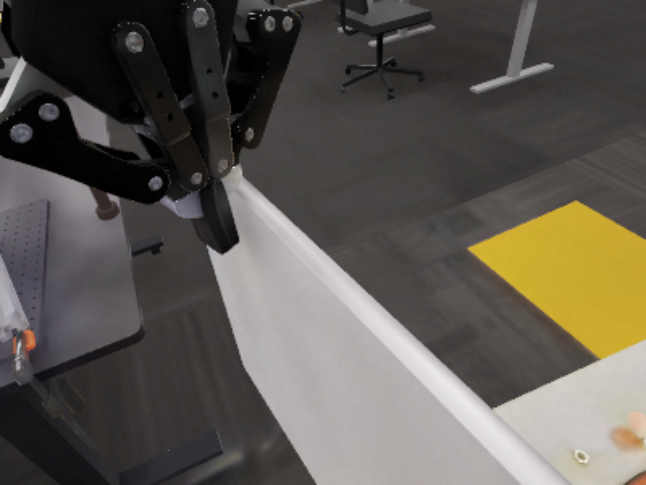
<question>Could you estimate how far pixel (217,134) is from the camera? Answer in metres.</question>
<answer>0.161 meters</answer>
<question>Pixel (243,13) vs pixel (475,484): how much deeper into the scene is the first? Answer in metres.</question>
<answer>0.033 meters</answer>
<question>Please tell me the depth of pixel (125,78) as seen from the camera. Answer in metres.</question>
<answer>0.131 meters</answer>
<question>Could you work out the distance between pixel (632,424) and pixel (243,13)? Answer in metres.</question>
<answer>0.726 meters</answer>
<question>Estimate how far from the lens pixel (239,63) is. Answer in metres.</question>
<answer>0.181 meters</answer>
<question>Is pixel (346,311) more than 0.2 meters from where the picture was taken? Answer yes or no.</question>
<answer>no</answer>
